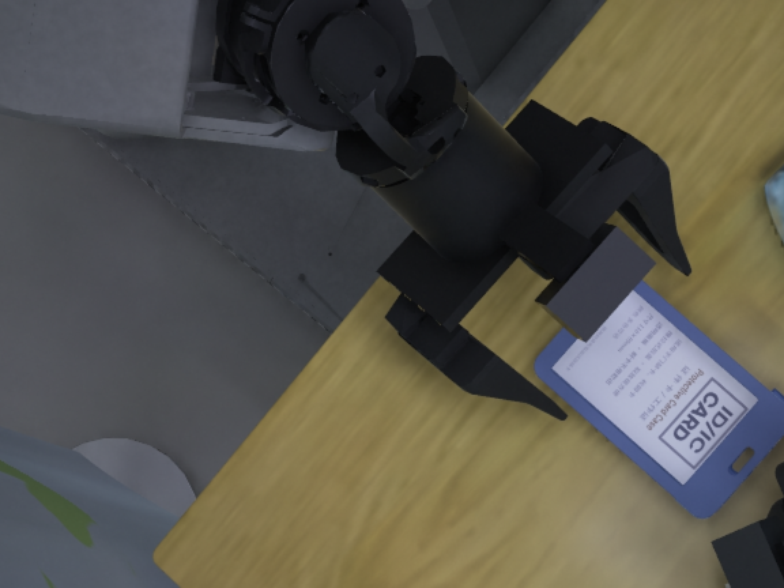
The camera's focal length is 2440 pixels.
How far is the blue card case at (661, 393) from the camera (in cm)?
112.6
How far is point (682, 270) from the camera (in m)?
1.091
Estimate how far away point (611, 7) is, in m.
1.172
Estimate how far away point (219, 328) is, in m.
1.922
